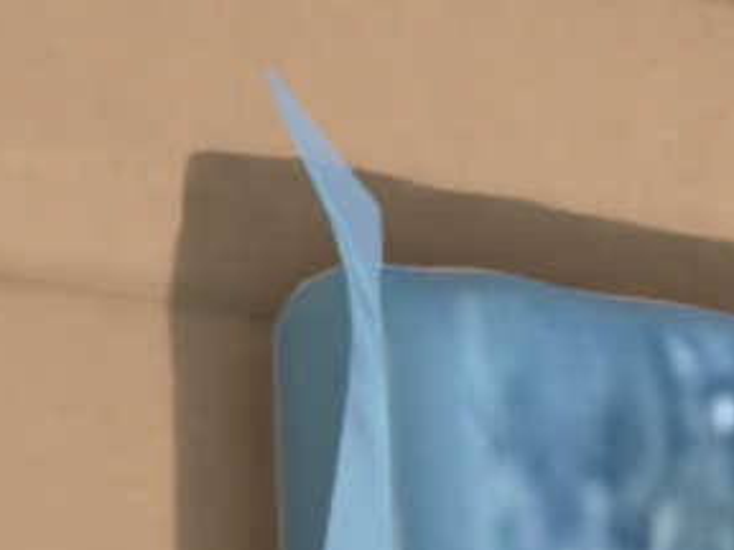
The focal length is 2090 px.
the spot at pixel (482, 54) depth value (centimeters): 13.9
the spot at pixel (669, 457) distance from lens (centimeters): 12.5
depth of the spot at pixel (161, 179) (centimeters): 12.4
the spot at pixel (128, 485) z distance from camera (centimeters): 11.9
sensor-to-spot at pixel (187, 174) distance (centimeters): 12.5
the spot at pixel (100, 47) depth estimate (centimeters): 12.3
